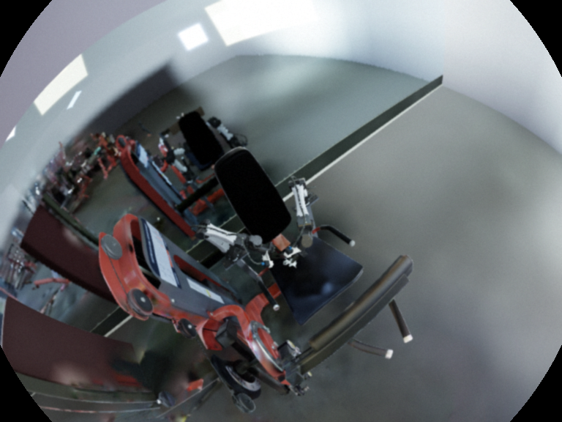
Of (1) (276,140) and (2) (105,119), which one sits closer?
(2) (105,119)

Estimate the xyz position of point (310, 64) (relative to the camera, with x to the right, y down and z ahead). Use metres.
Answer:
(0.256, -1.263, 1.547)

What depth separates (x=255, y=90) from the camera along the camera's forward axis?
1451 mm

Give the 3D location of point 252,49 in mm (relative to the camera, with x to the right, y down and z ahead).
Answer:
(-202, -1156, 1225)

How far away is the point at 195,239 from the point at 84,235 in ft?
3.494

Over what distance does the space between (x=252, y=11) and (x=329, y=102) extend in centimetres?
116.8

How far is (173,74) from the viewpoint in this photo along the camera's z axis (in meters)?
1.050

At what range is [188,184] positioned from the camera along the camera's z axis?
1.592 m

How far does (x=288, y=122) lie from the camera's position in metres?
1.806

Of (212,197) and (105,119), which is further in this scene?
(212,197)

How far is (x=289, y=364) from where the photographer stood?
2.314 feet

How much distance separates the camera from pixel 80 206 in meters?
1.087

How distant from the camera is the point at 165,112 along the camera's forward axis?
1173 millimetres

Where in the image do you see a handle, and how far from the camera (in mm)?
(330, 227), 1395 mm

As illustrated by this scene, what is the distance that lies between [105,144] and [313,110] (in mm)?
1768

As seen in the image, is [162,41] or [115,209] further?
[115,209]

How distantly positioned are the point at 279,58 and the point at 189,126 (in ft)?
2.845

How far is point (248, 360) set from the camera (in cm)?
89.7
